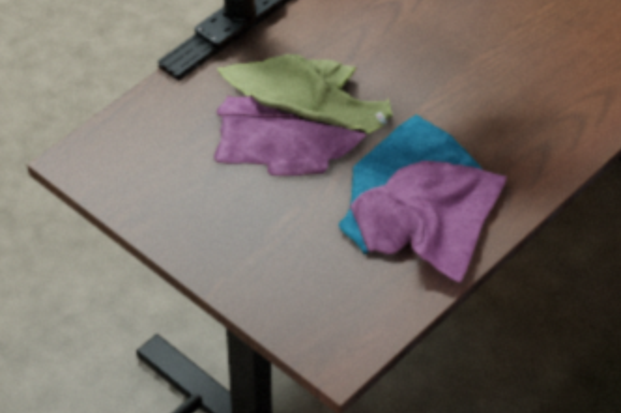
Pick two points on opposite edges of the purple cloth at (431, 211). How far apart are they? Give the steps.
Actual size ≈ 20.9 cm
Opposite edges: (370, 190), (480, 228)
Apparent size = sqrt((480 - 370)^2 + (228 - 190)^2) = 116 px
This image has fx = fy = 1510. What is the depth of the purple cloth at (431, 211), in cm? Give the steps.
Depth = focal length * actual size / apparent size = 1510 * 20.9 / 116 = 272.1 cm
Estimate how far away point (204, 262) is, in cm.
271.0
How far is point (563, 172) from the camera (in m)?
2.791
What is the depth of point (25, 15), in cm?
425.7
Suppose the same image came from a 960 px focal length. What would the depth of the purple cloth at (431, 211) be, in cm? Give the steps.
Depth = focal length * actual size / apparent size = 960 * 20.9 / 116 = 173.0 cm
